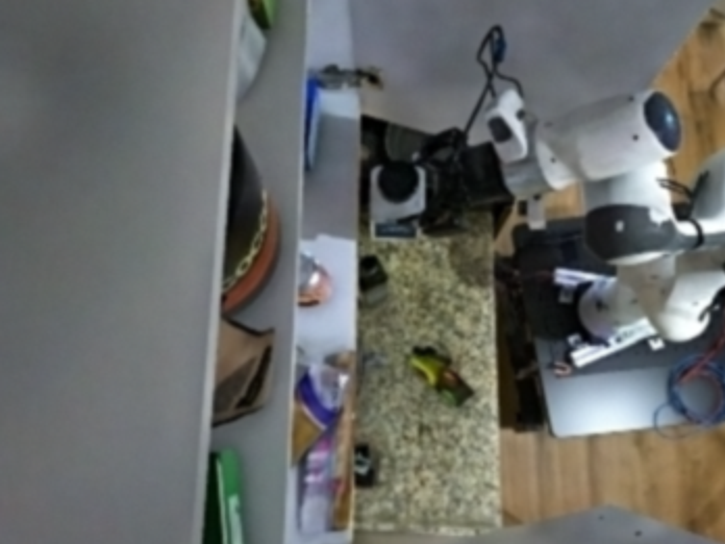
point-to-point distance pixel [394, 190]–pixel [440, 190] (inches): 2.4
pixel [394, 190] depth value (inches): 32.5
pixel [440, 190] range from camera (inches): 32.7
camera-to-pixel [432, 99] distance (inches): 40.0
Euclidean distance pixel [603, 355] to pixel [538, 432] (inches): 34.9
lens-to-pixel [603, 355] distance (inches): 65.4
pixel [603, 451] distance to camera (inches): 95.4
